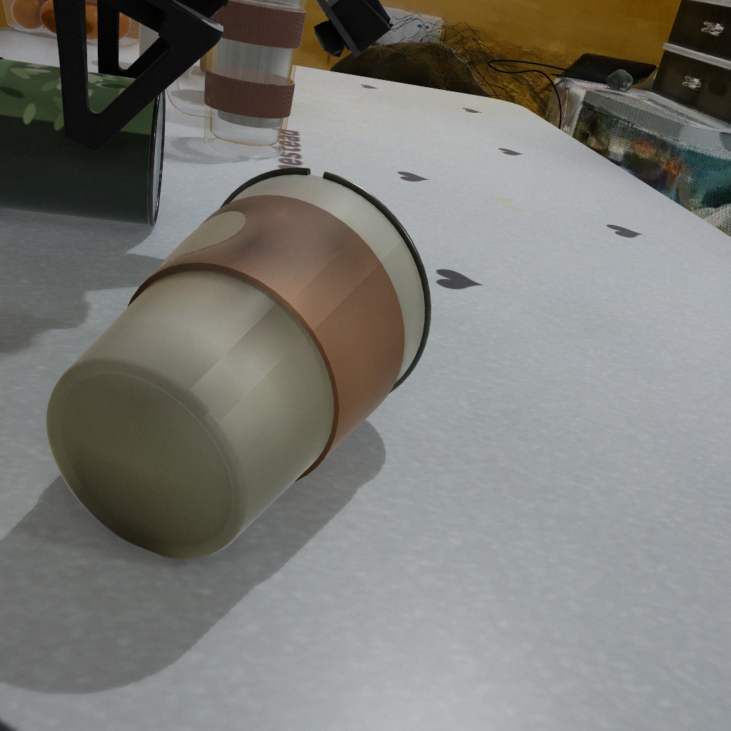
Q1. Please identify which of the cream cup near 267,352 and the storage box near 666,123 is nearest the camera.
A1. The cream cup sits closer.

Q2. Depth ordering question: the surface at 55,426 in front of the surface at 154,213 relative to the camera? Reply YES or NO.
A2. YES

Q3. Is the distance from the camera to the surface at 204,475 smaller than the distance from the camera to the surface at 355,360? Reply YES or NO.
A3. YES

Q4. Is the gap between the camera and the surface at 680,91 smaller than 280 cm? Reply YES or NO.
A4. YES

